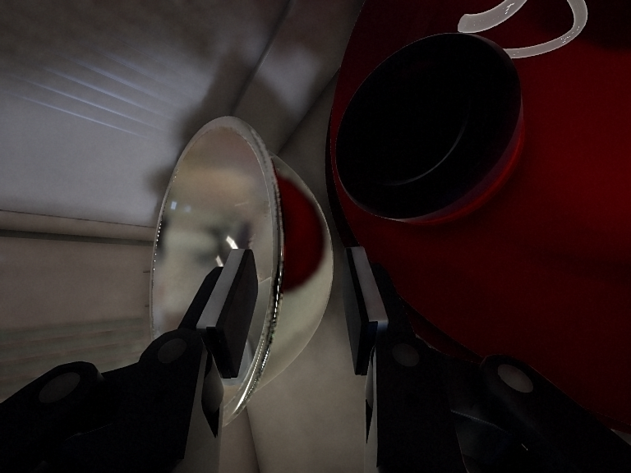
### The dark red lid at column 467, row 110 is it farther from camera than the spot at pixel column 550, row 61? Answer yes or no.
no

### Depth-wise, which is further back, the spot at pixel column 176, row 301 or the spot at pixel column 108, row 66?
the spot at pixel column 176, row 301

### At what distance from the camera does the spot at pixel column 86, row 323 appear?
201mm

